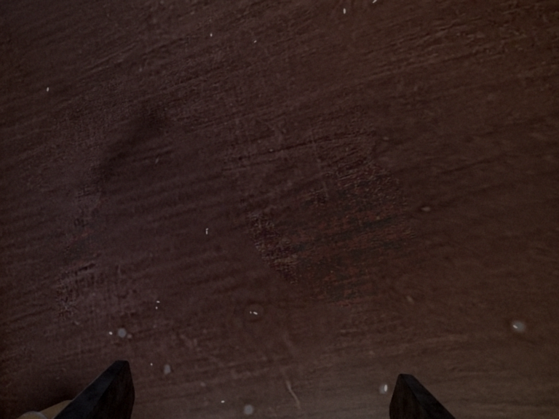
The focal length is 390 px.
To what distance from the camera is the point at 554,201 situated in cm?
25.5

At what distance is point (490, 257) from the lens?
0.255 meters

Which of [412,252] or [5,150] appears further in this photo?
[5,150]

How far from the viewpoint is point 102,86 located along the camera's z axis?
1.069 ft

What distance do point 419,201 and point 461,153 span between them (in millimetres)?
42

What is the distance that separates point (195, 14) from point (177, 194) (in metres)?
0.156

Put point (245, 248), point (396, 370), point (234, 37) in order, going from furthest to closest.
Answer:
point (234, 37)
point (245, 248)
point (396, 370)

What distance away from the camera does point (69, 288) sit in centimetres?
29.8

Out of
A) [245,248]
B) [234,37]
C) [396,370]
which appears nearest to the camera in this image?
[396,370]

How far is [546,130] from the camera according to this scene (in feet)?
0.863

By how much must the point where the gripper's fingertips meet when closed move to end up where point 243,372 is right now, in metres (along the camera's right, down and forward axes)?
(-0.020, 0.070, 0.171)

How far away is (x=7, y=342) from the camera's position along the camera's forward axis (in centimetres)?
29.9

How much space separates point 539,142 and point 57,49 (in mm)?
391

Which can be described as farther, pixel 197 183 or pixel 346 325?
pixel 197 183

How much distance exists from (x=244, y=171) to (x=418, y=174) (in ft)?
0.398

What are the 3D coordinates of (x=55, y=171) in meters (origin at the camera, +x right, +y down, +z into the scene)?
(-0.193, -0.033, 0.319)

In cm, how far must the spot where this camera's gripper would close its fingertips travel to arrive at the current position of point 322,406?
18.3

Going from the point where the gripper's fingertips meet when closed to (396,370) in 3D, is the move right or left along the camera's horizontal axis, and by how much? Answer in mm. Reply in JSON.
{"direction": "right", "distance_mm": 78}

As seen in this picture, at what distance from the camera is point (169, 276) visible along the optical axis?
0.287m

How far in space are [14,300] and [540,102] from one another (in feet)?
1.363

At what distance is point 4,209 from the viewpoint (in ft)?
1.055

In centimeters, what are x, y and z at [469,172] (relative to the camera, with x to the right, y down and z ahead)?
(12.3, -2.4, 26.6)

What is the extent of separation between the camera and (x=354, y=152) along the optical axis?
0.280m

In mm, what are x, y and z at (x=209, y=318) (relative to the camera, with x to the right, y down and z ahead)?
(-50, 79, 276)

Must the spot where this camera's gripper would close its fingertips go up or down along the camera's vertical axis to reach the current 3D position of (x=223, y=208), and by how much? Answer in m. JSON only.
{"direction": "up", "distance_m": 0.044}

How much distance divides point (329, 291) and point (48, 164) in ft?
0.850

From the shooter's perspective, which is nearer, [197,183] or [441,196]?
[441,196]
